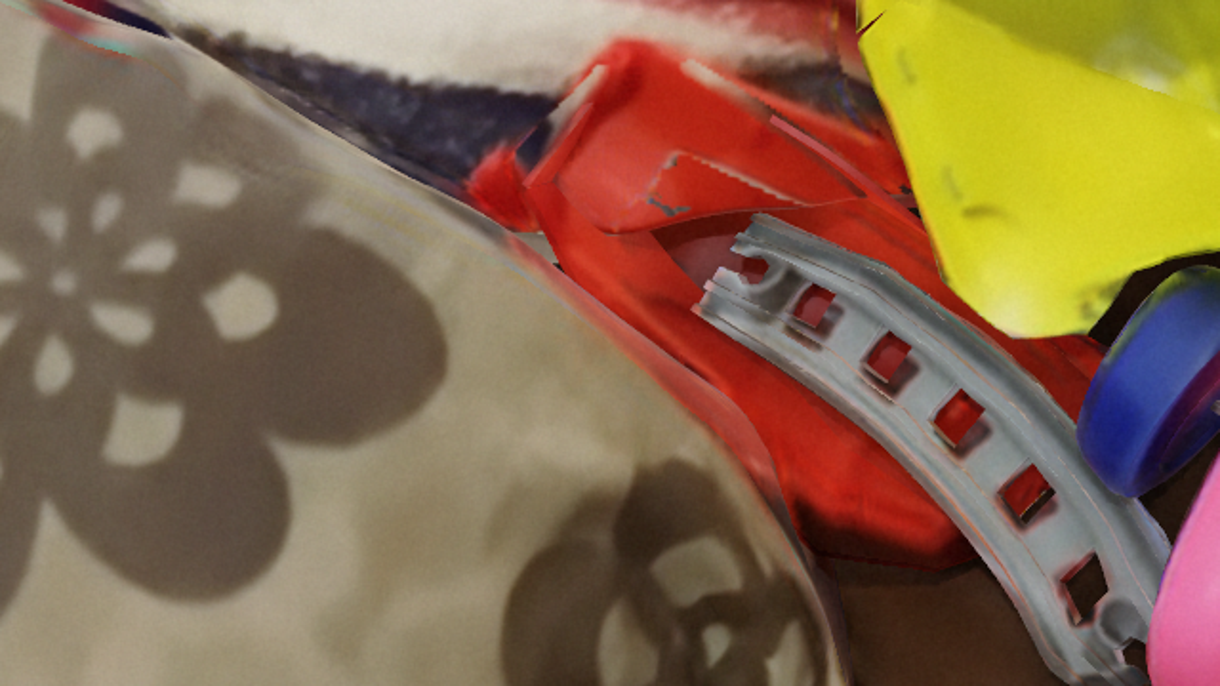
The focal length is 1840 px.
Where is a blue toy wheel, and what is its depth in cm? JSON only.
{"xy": [1129, 397], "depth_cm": 33.4}
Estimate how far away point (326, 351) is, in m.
0.292
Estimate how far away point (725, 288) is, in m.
0.390
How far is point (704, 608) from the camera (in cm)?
33.3
